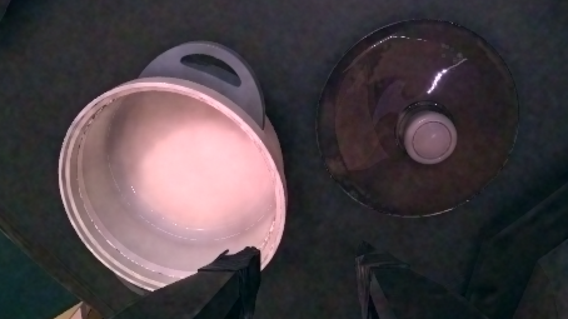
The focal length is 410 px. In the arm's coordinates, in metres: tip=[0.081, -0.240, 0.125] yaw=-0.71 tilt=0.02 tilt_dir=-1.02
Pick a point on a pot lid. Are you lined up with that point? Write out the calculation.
Pot lid: pixel (399, 89)
Spot straight below the gripper: (312, 154)
Gap right in the picture ≈ 0.044 m
Gap up in the picture ≈ 0.042 m
Picture right, in the arm's axes = (cos(yaw), sin(yaw)) = (cos(-0.71), sin(-0.71)) = (0.758, -0.652)
Picture up, in the arm's axes = (-sin(yaw), cos(yaw)) = (0.652, 0.758)
Move = gap right * picture right + gap up * picture up = 0.044 * (0.758, -0.652) + 0.042 * (0.652, 0.758) = (0.061, 0.003) m
New position = tip + move = (0.081, -0.240) + (0.061, 0.003) = (0.142, -0.237) m
Length of the move = sqrt(0.061^2 + 0.003^2) = 0.061 m
Lined up (within 0.02 m)? 0.061 >= 0.02, so no
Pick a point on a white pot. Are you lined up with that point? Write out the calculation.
White pot: pixel (184, 187)
Spot straight below the gripper: (312, 154)
Gap right in the picture ≈ -0.077 m
Gap up in the picture ≈ -0.018 m
Picture right, in the arm's axes = (cos(yaw), sin(yaw)) = (cos(-0.71), sin(-0.71)) = (0.758, -0.652)
Picture up, in the arm's axes = (-sin(yaw), cos(yaw)) = (0.652, 0.758)
Move = gap right * picture right + gap up * picture up = -0.077 * (0.758, -0.652) + (-0.018) * (0.652, 0.758) = (-0.070, 0.037) m
New position = tip + move = (0.081, -0.240) + (-0.070, 0.037) = (0.011, -0.203) m
Length of the move = sqrt((-0.070)^2 + 0.037^2) = 0.079 m
Lined up (within 0.02 m)? 0.079 >= 0.02, so no
